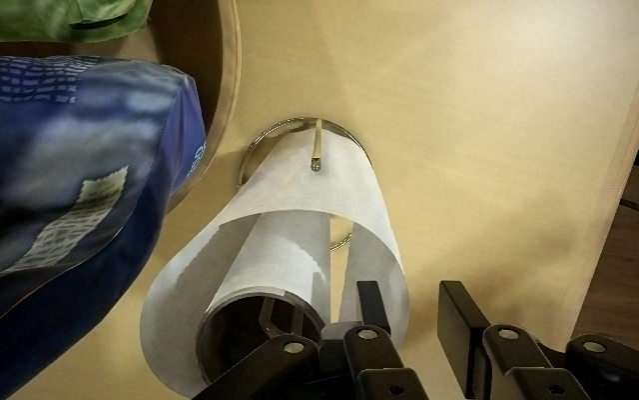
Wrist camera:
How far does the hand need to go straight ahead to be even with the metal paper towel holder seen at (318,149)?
84 millimeters.
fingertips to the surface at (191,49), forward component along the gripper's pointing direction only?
245 millimeters.
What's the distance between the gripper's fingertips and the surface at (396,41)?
299 millimeters.
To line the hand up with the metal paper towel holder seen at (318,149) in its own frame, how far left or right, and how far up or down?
32 millimeters to the left; 46 millimeters up.
